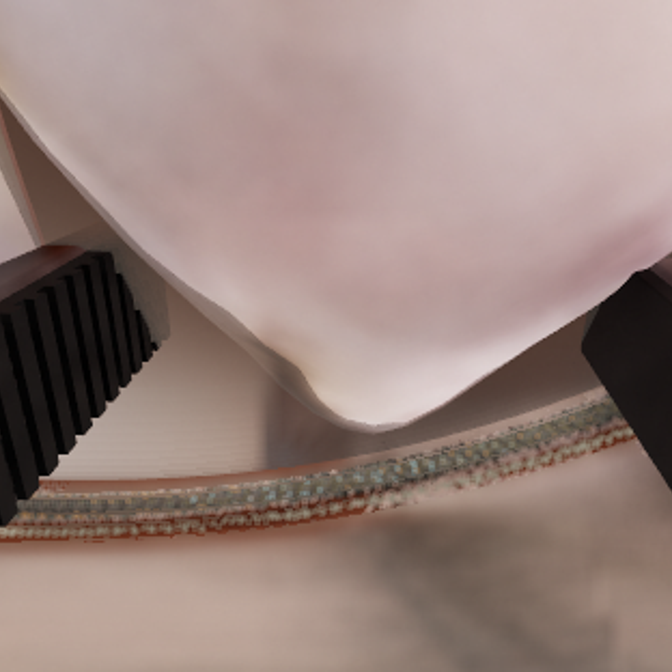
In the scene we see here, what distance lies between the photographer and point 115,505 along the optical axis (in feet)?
0.48

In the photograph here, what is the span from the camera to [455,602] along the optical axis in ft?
0.37

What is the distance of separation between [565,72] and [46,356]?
6.3 centimetres

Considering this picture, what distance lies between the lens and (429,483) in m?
0.13

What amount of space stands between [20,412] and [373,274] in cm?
4.2

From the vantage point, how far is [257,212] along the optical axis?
69 millimetres

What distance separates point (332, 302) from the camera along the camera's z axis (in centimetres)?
8.4

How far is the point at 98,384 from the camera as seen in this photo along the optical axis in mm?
84

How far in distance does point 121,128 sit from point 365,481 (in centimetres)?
9.7

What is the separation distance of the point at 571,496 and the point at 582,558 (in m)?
0.01

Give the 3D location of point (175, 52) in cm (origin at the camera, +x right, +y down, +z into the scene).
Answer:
(-1.4, -2.5, 5.5)

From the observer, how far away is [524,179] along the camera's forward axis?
0.06 m

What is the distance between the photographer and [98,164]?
0.229 feet

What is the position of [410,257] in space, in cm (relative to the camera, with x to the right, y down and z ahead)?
(1.0, -1.0, 7.5)

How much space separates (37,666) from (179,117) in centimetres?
11.6

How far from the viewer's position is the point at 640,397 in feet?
0.25

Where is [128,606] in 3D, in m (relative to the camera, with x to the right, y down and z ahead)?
(-0.042, 0.057, 0.132)
